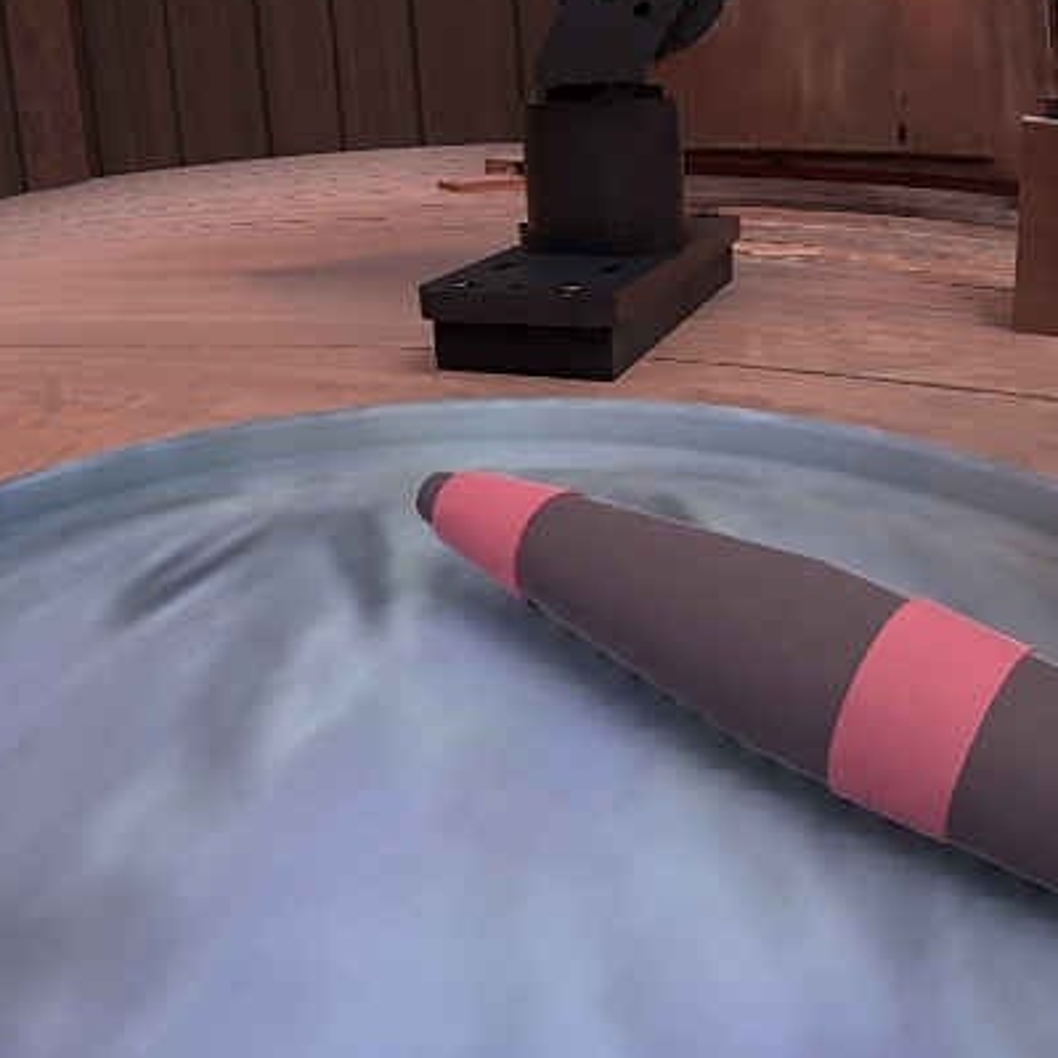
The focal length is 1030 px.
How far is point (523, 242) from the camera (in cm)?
38.4
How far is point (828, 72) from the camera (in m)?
0.583
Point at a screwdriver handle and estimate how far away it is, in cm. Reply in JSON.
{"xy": [977, 735], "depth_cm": 10.5}
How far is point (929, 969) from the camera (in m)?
0.100
